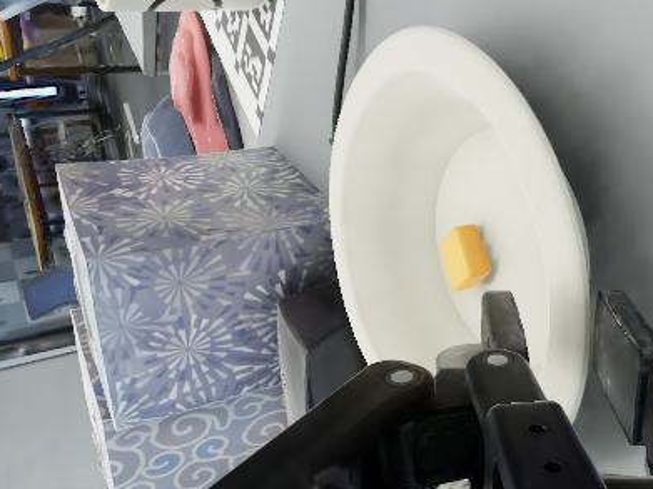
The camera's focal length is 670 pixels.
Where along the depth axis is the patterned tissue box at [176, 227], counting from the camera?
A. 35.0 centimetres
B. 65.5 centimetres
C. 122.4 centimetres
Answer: A
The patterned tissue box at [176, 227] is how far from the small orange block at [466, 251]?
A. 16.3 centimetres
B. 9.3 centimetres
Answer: A
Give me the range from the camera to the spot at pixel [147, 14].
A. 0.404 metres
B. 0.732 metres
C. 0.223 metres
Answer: B
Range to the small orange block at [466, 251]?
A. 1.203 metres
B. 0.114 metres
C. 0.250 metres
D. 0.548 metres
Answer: C
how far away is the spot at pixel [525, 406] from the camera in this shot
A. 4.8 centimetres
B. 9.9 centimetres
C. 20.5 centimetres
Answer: B
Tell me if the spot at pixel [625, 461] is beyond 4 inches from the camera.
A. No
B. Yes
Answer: B
